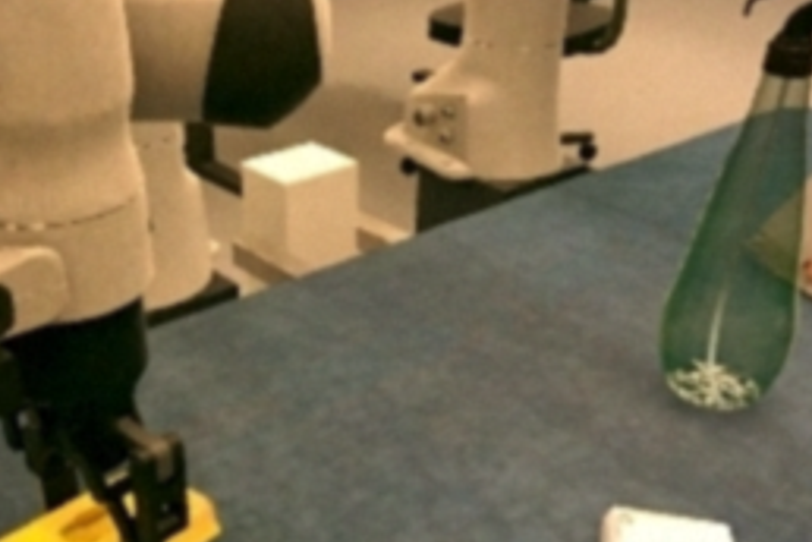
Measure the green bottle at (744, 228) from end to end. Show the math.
Physical size: about 23.4 cm
Edges: (714, 408), (770, 76)
Apparent size = sqrt((770 - 714)^2 + (408 - 76)^2) = 337 px
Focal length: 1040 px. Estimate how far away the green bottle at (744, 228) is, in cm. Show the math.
Distance = focal length * physical size / apparent size = 1040 * 23.4 / 337 = 72.2 cm
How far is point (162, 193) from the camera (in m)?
0.889
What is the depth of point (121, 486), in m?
0.527
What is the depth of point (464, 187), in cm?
120.5
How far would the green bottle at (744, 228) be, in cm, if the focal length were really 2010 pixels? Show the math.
Distance = focal length * physical size / apparent size = 2010 * 23.4 / 337 = 139.6 cm
